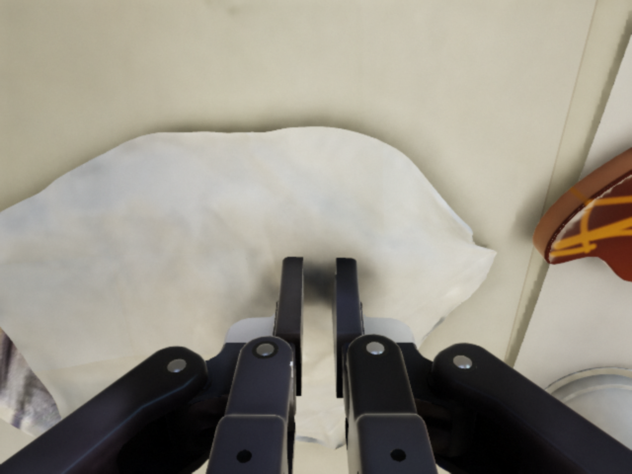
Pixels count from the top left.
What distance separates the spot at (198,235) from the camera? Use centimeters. Around 13.6cm
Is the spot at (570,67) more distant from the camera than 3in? Yes
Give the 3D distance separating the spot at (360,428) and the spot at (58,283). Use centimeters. Around 10.6cm
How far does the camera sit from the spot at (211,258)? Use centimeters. Around 14.0cm
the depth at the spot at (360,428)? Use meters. Around 0.081m
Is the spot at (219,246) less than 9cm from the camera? No
